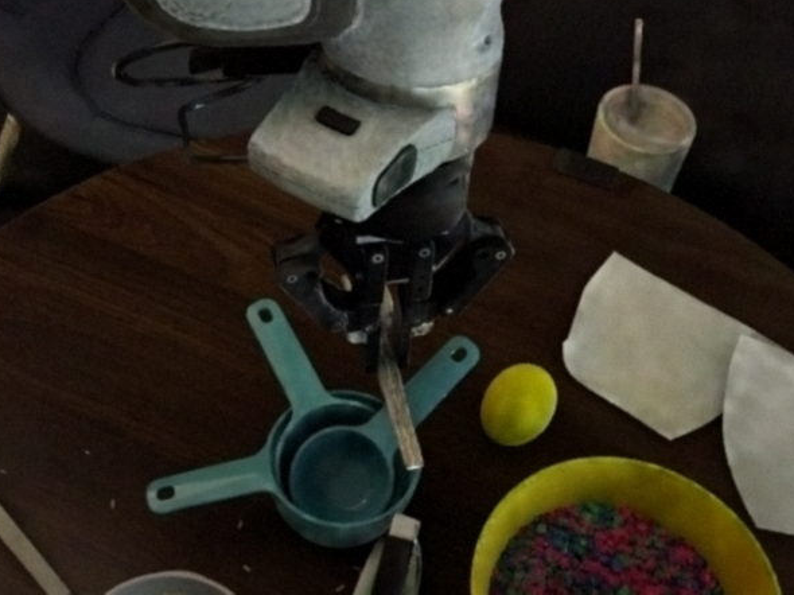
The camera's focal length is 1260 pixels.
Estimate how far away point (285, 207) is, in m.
0.943
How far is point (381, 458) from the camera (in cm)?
76.5
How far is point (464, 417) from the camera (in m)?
0.837
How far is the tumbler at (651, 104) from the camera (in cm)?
175.2
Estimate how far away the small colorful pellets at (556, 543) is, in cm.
74.8
